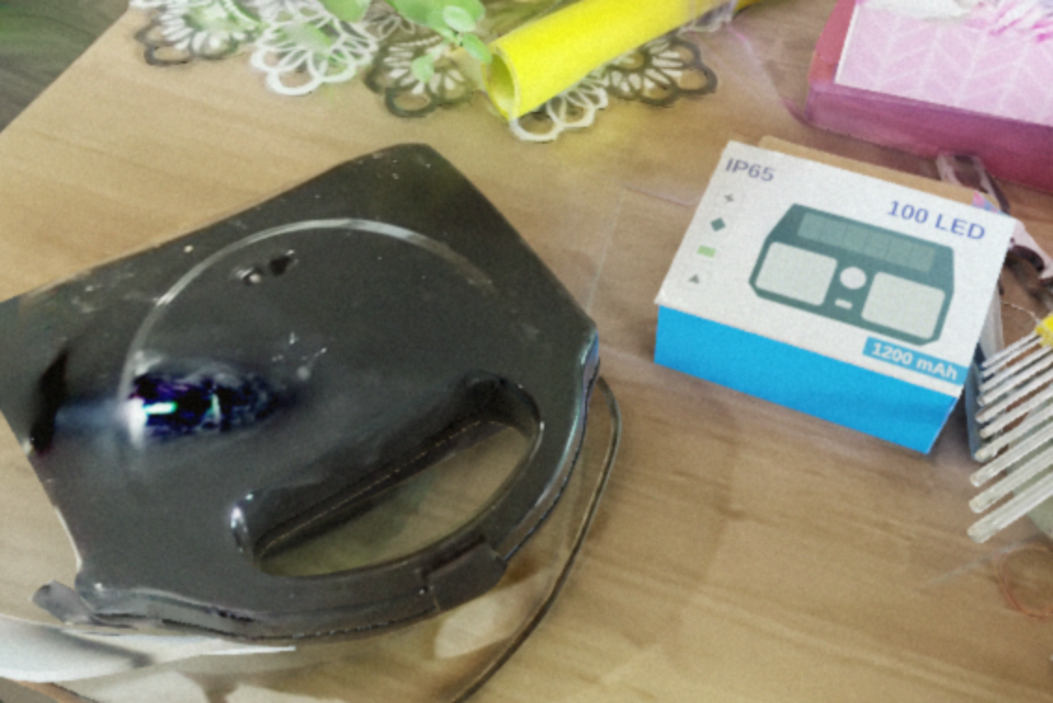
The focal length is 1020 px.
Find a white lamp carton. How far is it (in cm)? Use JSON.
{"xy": [852, 269], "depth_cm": 46.3}
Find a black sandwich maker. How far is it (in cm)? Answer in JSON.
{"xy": [297, 312], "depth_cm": 43.3}
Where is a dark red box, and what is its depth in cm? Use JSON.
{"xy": [886, 127], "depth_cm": 59.8}
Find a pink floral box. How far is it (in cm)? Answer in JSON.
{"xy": [983, 60], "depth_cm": 52.8}
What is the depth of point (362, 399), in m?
0.416
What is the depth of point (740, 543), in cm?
46.4
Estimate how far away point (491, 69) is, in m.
0.620
